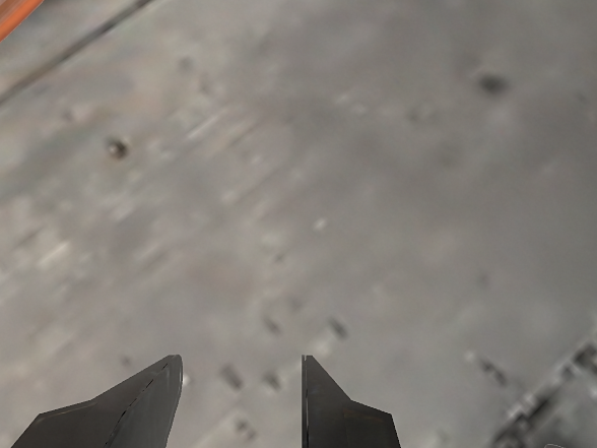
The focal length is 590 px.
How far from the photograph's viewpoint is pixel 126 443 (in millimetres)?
77

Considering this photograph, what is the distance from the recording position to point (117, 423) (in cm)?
7.6

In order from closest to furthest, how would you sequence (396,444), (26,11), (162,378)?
1. (396,444)
2. (162,378)
3. (26,11)

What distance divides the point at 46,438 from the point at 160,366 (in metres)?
0.030

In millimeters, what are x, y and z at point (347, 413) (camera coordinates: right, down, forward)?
(7, 25, 78)

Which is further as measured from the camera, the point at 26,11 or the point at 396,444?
the point at 26,11

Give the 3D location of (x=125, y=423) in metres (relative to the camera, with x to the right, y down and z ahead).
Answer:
(-0.023, 0.026, 0.077)

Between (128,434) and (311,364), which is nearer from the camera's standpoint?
(128,434)

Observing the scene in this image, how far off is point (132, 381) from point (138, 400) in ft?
0.034

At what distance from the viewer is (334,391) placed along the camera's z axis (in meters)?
0.088

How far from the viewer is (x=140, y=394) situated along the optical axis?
0.283 feet

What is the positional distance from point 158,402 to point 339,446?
37 millimetres

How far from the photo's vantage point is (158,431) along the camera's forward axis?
0.312ft

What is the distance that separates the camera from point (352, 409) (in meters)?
0.080

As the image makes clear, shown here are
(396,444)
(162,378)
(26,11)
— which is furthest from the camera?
(26,11)

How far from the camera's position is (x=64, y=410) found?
0.079m

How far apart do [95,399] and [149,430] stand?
0.010m

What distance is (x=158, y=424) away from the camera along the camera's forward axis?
95 mm

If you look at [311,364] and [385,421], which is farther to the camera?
[311,364]

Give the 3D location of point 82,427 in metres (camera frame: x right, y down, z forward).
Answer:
(-0.028, 0.026, 0.075)

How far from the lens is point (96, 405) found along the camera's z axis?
8.2 cm

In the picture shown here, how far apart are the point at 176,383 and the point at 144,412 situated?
22 millimetres
